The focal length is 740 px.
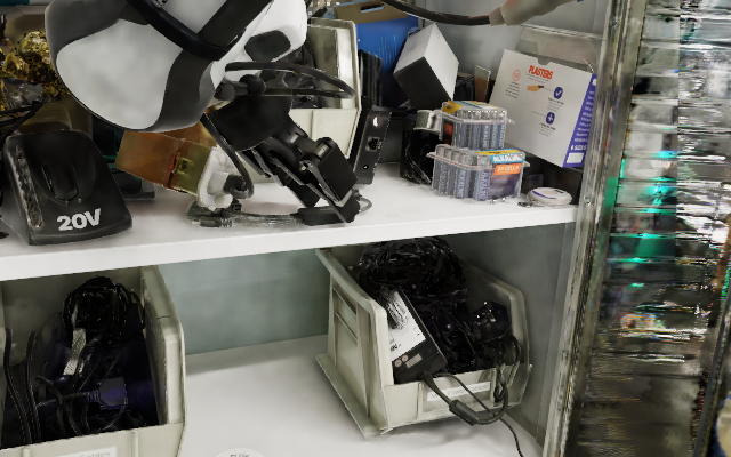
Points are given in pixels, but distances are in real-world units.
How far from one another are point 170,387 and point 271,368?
1.031ft

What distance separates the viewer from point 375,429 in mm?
915

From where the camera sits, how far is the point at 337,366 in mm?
1062

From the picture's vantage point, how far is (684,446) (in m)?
0.849

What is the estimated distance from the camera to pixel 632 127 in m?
0.734

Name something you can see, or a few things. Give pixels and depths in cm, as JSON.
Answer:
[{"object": "small battery pack", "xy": [480, 127], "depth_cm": 78.5}, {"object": "white blue box", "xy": [538, 111], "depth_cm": 80.7}, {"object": "black charger", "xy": [37, 206], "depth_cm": 59.0}, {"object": "black cable hank", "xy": [109, 322], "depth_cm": 86.3}, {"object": "grey bin", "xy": [370, 394], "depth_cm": 93.4}]

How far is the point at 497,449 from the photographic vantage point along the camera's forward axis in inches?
35.65

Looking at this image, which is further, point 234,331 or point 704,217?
point 234,331

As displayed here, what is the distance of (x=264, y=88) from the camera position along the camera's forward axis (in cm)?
53.2

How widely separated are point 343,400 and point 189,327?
26.4cm

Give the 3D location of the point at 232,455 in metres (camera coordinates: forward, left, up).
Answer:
(0.815, 0.147, -0.251)

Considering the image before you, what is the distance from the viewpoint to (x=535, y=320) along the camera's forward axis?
0.915 metres

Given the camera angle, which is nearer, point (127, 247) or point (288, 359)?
point (127, 247)

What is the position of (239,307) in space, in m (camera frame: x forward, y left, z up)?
(1.110, 0.190, -0.120)

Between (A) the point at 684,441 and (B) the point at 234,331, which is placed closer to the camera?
(A) the point at 684,441

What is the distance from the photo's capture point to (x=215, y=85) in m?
0.427

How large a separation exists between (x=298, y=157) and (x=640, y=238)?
38.5 centimetres

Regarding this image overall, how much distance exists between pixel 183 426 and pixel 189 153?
361 mm
